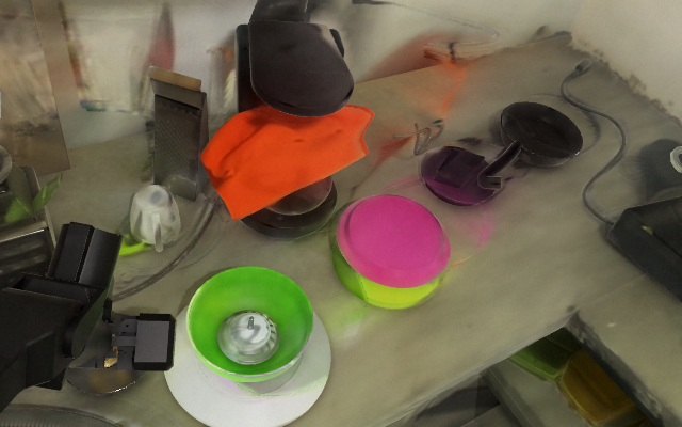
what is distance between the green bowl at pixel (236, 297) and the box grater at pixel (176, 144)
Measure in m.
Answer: 0.262 metres
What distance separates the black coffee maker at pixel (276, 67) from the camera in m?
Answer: 0.817 metres
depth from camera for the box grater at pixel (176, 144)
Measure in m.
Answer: 0.927 metres
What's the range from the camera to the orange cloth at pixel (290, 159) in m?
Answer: 0.865 metres
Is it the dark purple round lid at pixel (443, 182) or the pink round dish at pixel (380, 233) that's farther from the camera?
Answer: The dark purple round lid
